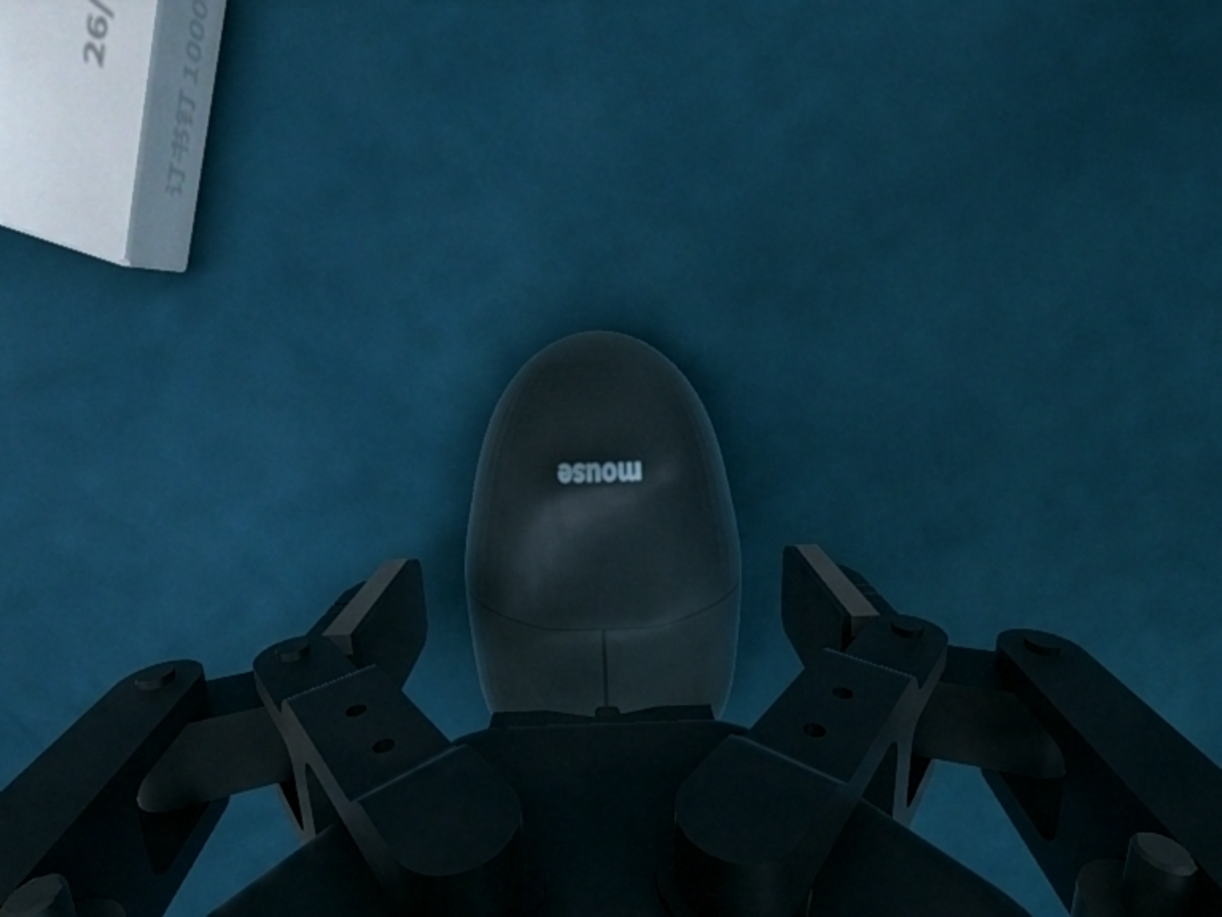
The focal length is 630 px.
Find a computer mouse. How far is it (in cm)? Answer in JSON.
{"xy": [581, 467], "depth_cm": 12.8}
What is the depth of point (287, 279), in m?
0.15
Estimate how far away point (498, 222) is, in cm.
14.9
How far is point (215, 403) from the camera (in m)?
0.16
